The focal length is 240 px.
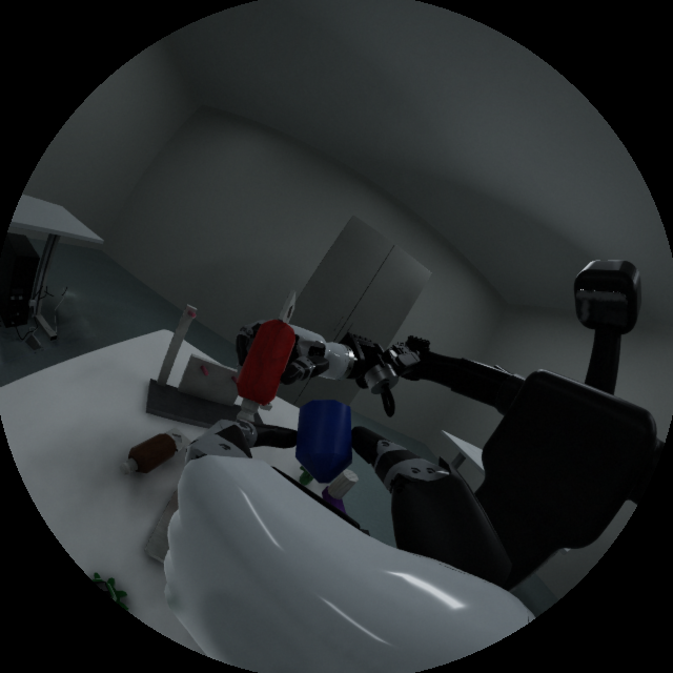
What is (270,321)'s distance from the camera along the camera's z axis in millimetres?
218

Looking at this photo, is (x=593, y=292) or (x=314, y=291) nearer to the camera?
(x=593, y=292)

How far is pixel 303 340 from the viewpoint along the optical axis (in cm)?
29.0

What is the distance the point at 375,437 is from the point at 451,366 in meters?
0.486

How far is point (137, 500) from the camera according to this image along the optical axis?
0.163 metres

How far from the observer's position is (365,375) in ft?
1.334

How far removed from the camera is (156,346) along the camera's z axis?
0.493 meters

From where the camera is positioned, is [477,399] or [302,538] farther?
[477,399]

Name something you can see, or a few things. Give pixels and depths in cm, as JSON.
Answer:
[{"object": "red faceted cylinder", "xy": [255, 376], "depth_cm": 19.1}, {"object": "rack", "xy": [206, 382], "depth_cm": 42.8}]

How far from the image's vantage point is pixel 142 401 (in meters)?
0.314

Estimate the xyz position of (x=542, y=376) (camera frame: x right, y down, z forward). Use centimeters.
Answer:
(36.9, 7.3, 31.1)

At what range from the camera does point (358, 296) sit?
1.992 meters

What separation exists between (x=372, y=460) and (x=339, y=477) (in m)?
0.135

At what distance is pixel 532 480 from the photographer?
0.227m

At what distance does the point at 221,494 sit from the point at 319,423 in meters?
0.076

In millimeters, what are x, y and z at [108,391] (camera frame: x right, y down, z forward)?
(-385, 93, 264)

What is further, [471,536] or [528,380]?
[528,380]

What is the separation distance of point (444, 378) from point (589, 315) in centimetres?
36.7
